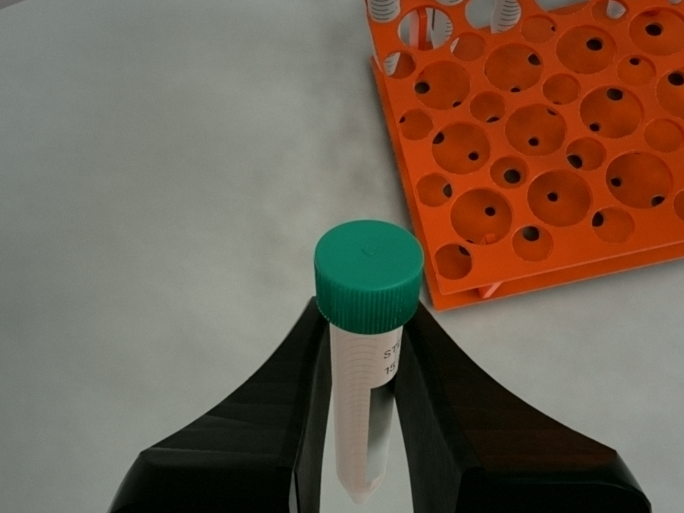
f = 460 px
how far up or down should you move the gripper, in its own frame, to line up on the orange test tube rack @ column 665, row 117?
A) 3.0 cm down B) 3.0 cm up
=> B
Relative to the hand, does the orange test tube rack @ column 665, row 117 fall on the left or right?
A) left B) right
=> B
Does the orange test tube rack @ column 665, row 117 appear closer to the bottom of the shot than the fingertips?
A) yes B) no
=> B
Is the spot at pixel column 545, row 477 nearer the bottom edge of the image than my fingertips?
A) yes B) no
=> A
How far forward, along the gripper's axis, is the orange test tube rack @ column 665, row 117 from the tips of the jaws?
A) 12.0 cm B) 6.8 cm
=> A
